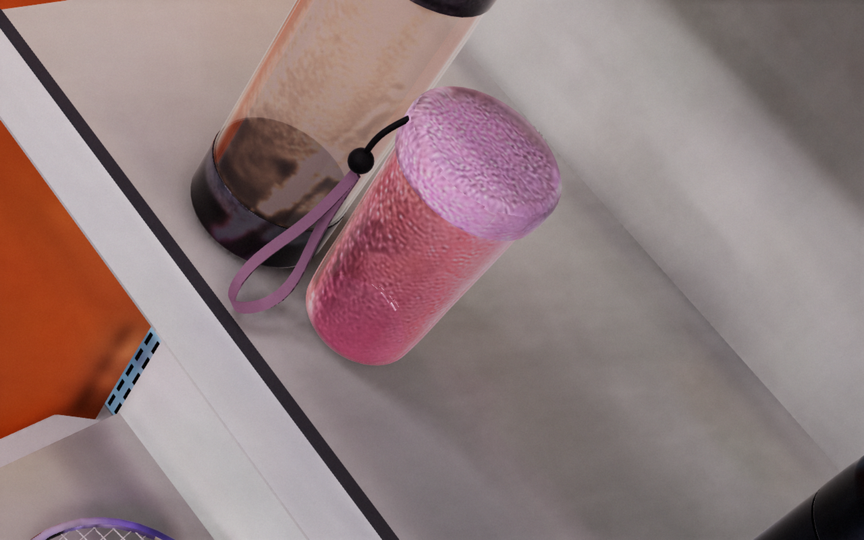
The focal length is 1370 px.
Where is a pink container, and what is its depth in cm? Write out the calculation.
Location: (379, 270)
Opposite edges: (309, 319), (521, 116)
Size in the image = sqrt((521 - 309)^2 + (319 - 116)^2) = 294 px
Real size: about 14.1 cm
Depth = focal length * real size / size in the image = 1370 * 14.1 / 294 = 65.7 cm
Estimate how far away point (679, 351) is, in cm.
80.1
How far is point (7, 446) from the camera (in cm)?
118.7
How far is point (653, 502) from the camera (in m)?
0.708
